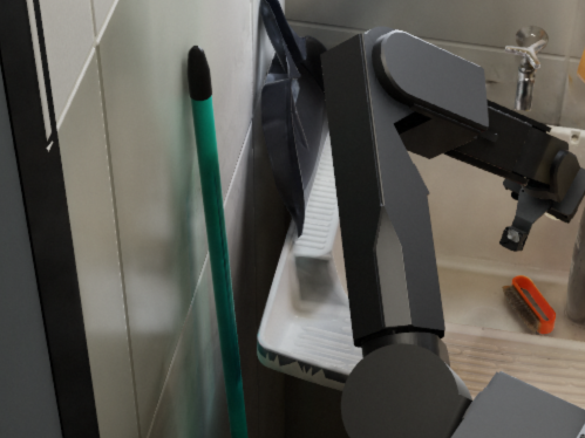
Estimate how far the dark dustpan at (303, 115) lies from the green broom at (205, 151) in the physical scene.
0.48 m
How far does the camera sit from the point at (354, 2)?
2.06 m
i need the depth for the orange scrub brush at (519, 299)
2.24 m
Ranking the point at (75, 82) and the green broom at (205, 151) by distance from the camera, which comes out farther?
the green broom at (205, 151)
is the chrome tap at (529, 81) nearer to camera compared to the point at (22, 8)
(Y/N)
N
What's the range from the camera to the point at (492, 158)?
1.77 m
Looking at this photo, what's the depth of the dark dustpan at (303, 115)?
2.07 m
